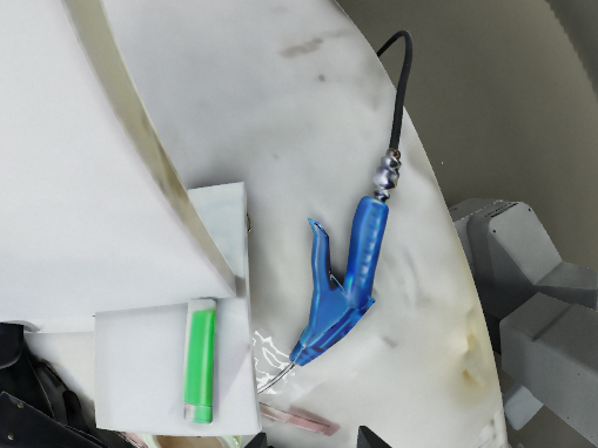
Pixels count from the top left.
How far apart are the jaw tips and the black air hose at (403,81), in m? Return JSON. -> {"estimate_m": 0.306}
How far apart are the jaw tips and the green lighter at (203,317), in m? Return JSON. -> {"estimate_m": 0.112}
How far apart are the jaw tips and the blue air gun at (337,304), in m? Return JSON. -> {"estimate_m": 0.163}
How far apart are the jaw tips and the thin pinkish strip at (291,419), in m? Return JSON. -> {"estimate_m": 0.228}
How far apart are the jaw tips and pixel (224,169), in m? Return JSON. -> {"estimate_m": 0.230}
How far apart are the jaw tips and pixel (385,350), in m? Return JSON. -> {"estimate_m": 0.219}
